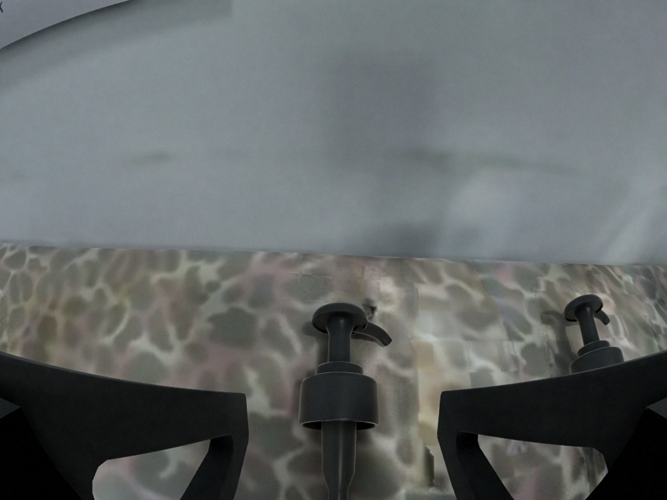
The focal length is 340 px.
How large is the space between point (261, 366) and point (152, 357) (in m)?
0.06

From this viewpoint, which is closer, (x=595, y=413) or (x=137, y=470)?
(x=595, y=413)

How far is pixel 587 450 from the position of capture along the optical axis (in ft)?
0.37

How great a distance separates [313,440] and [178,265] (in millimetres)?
126

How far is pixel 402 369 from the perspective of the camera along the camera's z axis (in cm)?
15.0

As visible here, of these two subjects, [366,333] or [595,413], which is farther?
[366,333]

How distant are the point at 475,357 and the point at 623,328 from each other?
4.77 inches

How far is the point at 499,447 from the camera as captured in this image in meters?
0.12

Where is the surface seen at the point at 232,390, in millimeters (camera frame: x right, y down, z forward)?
(-46, 64, 139)

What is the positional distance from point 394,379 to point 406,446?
0.03 metres

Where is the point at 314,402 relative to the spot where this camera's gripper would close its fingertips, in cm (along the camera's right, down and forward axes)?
(-1.0, 0.8, 2.8)

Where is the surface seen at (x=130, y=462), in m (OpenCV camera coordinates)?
(-0.089, 0.093, 0.109)

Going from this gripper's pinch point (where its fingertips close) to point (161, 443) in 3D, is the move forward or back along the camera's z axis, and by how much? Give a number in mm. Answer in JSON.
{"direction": "back", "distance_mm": 43}

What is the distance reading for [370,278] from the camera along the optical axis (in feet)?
0.61

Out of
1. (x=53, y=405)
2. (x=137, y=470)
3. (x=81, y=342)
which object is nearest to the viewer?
(x=53, y=405)

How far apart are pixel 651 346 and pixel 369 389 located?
0.21m

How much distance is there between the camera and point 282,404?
0.447 feet

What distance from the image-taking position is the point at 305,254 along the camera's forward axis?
199 mm

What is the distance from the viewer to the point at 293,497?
0.11 metres

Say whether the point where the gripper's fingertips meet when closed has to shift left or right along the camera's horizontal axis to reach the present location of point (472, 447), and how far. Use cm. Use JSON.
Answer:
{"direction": "right", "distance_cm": 3.0}

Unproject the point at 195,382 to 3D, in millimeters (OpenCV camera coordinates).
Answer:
(-64, 62, 140)

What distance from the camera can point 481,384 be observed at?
0.471 feet

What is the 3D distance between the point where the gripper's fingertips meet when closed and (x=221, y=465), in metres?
0.03

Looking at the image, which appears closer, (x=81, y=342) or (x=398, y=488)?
(x=398, y=488)

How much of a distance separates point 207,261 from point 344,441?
13.1cm

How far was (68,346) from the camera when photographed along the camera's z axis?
0.14 meters

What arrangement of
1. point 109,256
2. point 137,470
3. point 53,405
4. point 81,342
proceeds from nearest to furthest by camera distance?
point 53,405 → point 137,470 → point 81,342 → point 109,256
